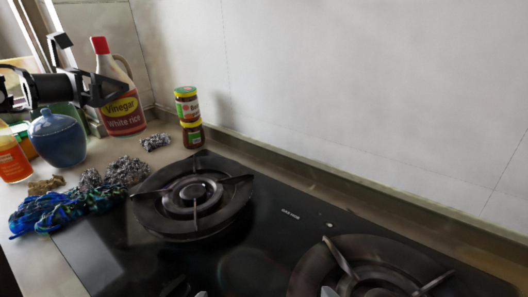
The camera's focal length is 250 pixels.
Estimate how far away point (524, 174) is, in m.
0.38
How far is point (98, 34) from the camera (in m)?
0.80
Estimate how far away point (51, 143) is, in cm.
65.6
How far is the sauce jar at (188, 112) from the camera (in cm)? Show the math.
Physical size ≈ 17.5 cm
Opposite edges: (185, 92), (195, 148)
Size in pixels = √((195 - 185)² + (148 - 92)²) = 57 px
Distance = focal length · physical size / size in pixels = 250 · 17.5 / 57 = 76.8 cm
